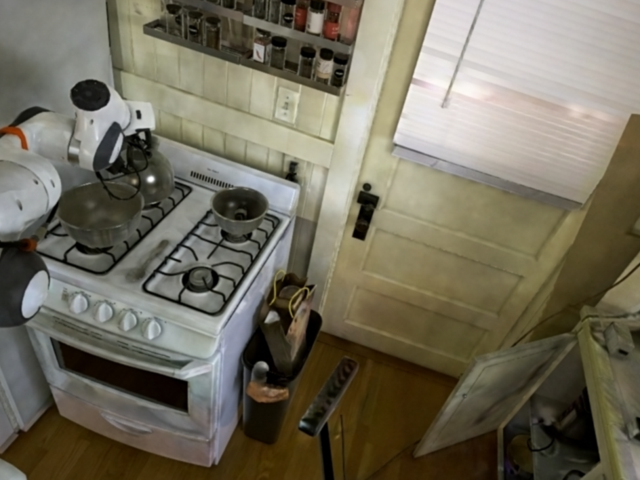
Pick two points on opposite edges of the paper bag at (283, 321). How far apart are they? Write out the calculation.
Actual size ≈ 35.6 cm
Opposite edges: (277, 370), (291, 272)
Size in pixels = sqrt((291 - 277)^2 + (370 - 272)^2) = 99 px
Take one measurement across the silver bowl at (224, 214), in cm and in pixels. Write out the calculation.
Actual size ≈ 16.1 cm
Opposite edges: (213, 210), (267, 210)
Size in pixels = 267 - 213 = 54 px
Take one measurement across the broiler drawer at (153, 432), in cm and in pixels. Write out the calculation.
Actual size ≈ 61.8 cm
Opposite edges: (57, 406), (216, 450)
Size in pixels = sqrt((216 - 57)^2 + (450 - 406)^2) = 165 px
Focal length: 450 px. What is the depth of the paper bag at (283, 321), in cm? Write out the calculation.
Distance = focal length * actual size / size in pixels = 450 * 35.6 / 99 = 161.8 cm
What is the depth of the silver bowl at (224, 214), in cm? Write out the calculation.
Distance = focal length * actual size / size in pixels = 450 * 16.1 / 54 = 134.2 cm
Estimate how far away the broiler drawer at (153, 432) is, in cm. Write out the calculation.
Distance = focal length * actual size / size in pixels = 450 * 61.8 / 165 = 168.5 cm
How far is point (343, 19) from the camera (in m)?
1.30
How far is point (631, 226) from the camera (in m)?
1.44
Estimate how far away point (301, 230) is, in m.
1.82
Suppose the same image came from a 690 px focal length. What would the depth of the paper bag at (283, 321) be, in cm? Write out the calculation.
Distance = focal length * actual size / size in pixels = 690 * 35.6 / 99 = 248.1 cm
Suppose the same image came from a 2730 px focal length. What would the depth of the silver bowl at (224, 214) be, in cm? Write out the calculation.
Distance = focal length * actual size / size in pixels = 2730 * 16.1 / 54 = 813.9 cm
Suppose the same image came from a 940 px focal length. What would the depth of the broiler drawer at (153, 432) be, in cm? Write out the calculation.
Distance = focal length * actual size / size in pixels = 940 * 61.8 / 165 = 352.1 cm
